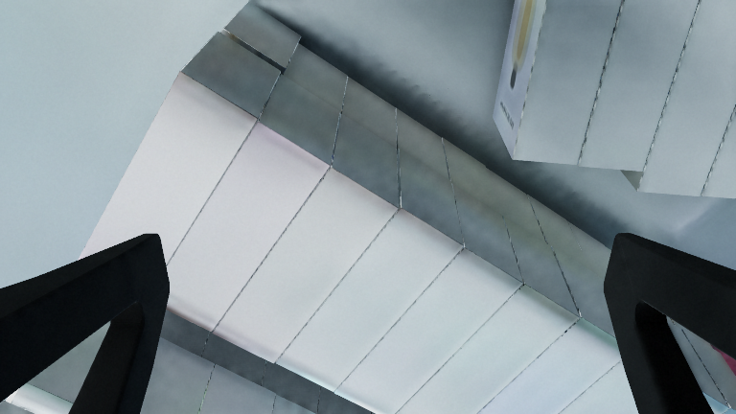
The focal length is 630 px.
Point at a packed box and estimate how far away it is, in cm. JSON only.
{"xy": [649, 43], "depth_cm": 24.3}
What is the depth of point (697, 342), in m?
0.309
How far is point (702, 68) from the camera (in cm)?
24.8
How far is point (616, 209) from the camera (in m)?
0.339
